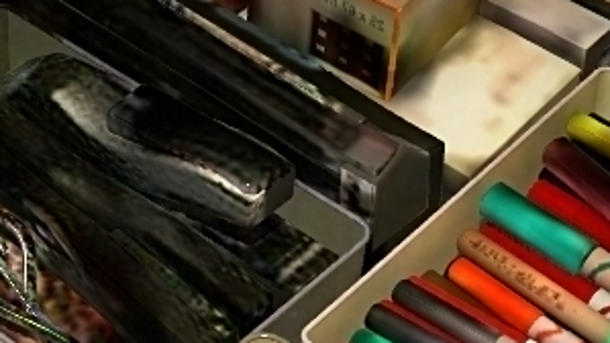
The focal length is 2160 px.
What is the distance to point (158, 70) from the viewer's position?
3.224ft

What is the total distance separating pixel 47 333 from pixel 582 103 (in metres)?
0.28

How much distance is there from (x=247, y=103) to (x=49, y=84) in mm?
92

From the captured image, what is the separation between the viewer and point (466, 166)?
0.96 metres

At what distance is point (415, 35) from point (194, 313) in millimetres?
187

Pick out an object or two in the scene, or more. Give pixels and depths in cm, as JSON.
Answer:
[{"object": "teal marker", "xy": [541, 221], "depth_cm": 91.2}, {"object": "maroon marker", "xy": [568, 164], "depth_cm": 94.6}]

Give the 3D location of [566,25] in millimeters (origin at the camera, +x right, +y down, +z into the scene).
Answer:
(122, -68, 1018)

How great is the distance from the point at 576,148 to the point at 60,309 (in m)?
0.24

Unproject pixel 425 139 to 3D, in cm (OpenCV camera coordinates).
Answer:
(5.2, -1.4, 94.3)

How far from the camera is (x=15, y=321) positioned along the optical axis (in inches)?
33.95

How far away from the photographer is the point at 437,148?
94.1cm

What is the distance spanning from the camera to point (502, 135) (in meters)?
0.98

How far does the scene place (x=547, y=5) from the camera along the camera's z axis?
1.03 meters

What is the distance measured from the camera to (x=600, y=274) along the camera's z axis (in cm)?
90.0

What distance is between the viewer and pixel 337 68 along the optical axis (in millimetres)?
998
